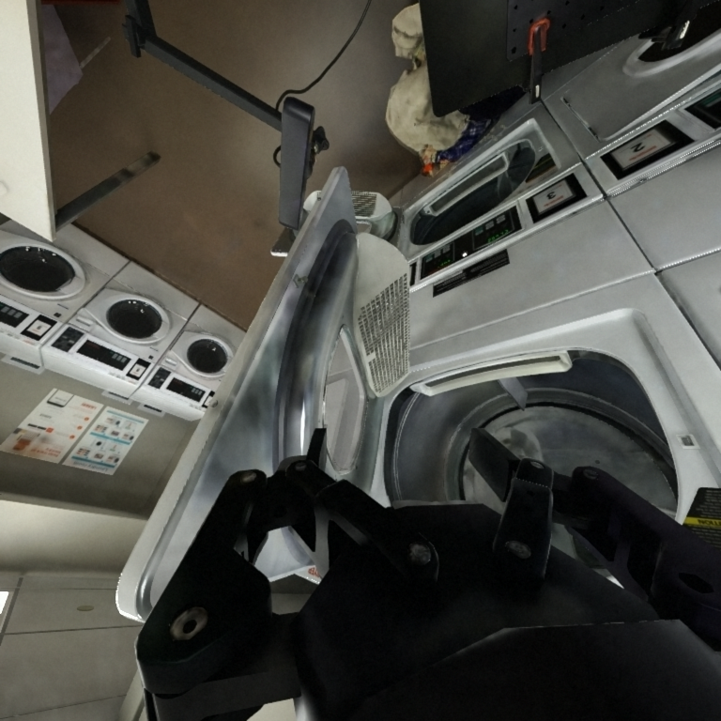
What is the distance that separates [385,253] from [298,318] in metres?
0.199

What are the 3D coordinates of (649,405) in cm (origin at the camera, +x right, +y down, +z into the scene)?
(69.3, 10.7, 61.7)

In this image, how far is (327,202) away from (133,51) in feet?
1.255

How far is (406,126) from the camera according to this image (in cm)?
117.8

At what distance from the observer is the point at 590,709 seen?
0.025 m

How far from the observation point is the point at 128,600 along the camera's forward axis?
113 millimetres

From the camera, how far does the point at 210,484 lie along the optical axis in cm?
14.8

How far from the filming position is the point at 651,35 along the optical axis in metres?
0.469

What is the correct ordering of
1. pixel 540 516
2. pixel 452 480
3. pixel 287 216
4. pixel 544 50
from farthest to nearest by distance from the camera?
pixel 452 480 > pixel 544 50 > pixel 287 216 > pixel 540 516

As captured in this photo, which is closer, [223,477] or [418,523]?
[418,523]

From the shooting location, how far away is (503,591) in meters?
0.060

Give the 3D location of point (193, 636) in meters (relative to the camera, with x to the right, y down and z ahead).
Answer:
(-0.032, 0.053, 0.049)

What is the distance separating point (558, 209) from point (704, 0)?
1.079 feet

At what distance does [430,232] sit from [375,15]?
917 millimetres

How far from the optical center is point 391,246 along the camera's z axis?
36.9 cm

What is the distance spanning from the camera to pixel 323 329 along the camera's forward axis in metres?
0.248

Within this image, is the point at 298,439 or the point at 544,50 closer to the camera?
the point at 298,439
